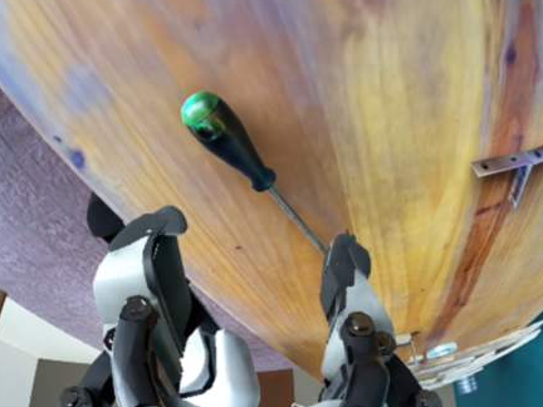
(1) Give the horizontal offset in the image from the fingertips to the angle bracket at [503, 161].
Solution: 7.8in right
(2) Where's the spot at [231, 141] relative to the claw, left or right?
Solution: left
(3) Is the closest approach of the TCP's axis to the spot at [231, 145] within 0.44in?
Solution: no
(4) What's the camera's distance to the angle bracket at [503, 161]?
Solution: 7.2in
